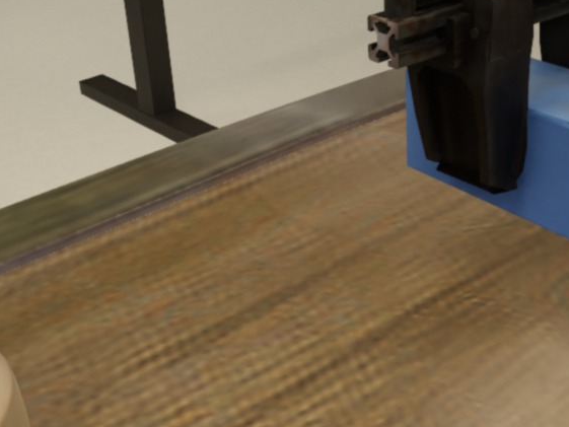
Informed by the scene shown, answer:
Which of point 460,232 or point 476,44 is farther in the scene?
point 460,232

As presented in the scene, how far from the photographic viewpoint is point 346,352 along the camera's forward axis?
0.852 ft

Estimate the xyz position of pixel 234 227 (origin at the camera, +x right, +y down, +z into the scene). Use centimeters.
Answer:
(-1.7, 0.5, 32.4)

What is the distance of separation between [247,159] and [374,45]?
0.493 feet

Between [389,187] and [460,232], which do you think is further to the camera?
[389,187]

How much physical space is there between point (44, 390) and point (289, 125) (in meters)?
0.171

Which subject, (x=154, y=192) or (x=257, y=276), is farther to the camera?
(x=154, y=192)

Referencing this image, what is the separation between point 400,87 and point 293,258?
0.454 ft

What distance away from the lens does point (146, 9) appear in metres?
2.103

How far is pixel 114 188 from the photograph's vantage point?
1.139 feet

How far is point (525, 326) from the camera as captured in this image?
0.872ft

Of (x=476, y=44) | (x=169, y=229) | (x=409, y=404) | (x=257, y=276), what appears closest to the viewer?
(x=476, y=44)

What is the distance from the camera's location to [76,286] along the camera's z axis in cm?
29.7

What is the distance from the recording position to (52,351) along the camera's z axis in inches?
10.53

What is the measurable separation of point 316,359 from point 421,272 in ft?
0.171

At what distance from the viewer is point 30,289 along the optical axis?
29.7 centimetres

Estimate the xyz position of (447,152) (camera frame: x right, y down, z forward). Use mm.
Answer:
(42, -16, 250)

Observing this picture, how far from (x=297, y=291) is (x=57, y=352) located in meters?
0.072

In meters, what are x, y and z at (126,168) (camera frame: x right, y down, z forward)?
(-0.060, -0.017, 0.361)

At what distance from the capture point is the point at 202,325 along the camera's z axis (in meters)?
0.275

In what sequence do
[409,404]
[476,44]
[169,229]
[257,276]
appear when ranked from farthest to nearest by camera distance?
1. [169,229]
2. [257,276]
3. [409,404]
4. [476,44]

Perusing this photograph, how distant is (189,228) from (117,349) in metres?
0.068

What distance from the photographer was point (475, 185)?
244 mm
